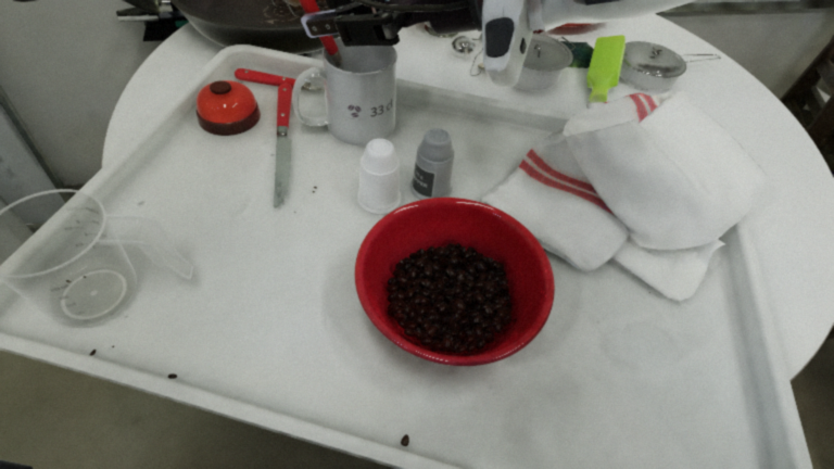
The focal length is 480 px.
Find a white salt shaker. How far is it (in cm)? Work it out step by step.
Pixel: (374, 179)
Edges: (379, 138), (379, 214)
Apparent size = 214 - 138 = 76 px
True size ~ 7.9 cm
Distance from the camera = focal length * true size / apparent size = 480 * 7.9 / 76 = 49.9 cm
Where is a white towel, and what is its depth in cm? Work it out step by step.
Pixel: (611, 188)
Edges: (557, 129), (722, 245)
Apparent size = sqrt((722 - 557)**2 + (245 - 129)**2) = 202 px
True size ~ 20.7 cm
Distance from the camera = focal length * true size / apparent size = 480 * 20.7 / 202 = 49.2 cm
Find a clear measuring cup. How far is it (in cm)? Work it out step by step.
Pixel: (77, 284)
Edges: (57, 190), (116, 313)
Apparent size = sqrt((116 - 57)**2 + (313 - 190)**2) = 136 px
True size ~ 10.6 cm
Distance from the camera = focal length * true size / apparent size = 480 * 10.6 / 136 = 37.4 cm
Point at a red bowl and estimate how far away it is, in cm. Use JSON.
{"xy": [513, 250], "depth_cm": 43.1}
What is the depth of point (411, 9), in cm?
37.0
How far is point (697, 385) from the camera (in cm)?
39.9
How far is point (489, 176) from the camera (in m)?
0.543
